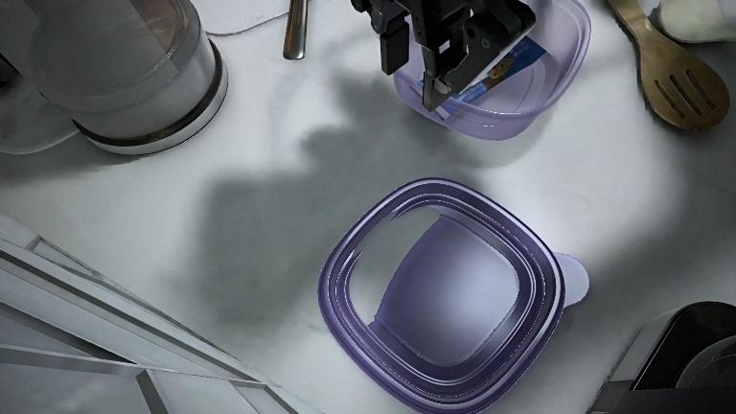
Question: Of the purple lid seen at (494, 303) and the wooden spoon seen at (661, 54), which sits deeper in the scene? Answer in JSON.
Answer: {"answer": "wooden spoon"}

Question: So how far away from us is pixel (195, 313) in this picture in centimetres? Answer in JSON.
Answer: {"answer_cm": 34.3}

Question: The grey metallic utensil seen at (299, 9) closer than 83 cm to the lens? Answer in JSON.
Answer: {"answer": true}

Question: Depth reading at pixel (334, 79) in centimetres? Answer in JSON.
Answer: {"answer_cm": 43.5}

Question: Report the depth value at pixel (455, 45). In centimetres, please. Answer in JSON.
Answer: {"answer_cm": 26.4}

